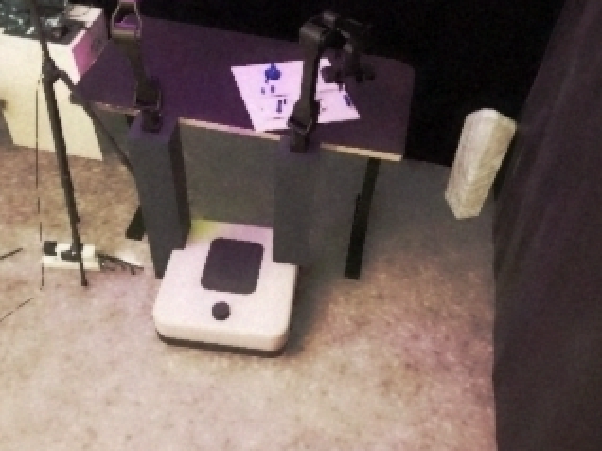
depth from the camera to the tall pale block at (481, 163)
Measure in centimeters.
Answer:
About 265 cm.
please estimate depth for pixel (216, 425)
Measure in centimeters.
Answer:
About 210 cm.
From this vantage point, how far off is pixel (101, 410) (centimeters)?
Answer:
About 211 cm.
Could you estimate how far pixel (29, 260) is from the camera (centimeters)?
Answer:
About 257 cm.
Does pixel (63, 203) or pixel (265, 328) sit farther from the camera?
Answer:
Pixel (63, 203).
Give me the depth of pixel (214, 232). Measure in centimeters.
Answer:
About 246 cm.
